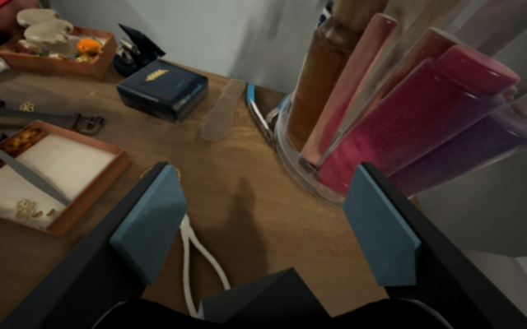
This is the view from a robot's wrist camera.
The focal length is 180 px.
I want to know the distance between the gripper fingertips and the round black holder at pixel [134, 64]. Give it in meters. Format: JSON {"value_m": 0.31}
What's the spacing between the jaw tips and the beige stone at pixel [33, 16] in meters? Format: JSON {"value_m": 0.38}
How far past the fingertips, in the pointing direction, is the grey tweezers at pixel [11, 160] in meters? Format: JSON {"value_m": 0.06}
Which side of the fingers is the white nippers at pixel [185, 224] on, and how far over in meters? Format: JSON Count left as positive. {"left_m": 0.08}
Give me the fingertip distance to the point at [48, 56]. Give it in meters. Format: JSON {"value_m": 0.34}
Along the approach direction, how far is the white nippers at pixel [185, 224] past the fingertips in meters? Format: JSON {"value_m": 0.04}
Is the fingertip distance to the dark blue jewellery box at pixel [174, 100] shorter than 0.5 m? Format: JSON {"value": true}
